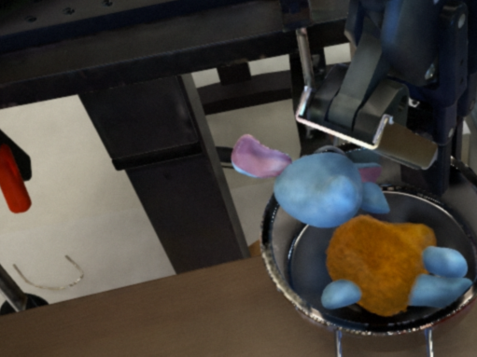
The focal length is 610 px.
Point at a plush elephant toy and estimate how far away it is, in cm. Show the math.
Pixel: (360, 251)
Opposite edges: (273, 149), (415, 305)
Apparent size = sqrt((415 - 273)**2 + (305 - 149)**2) = 211 px
Physical size ~ 8.7 cm
Distance = focal length * physical size / apparent size = 610 * 8.7 / 211 = 25.2 cm
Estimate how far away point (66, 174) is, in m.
1.46
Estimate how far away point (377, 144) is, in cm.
19.0
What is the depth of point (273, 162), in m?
0.27
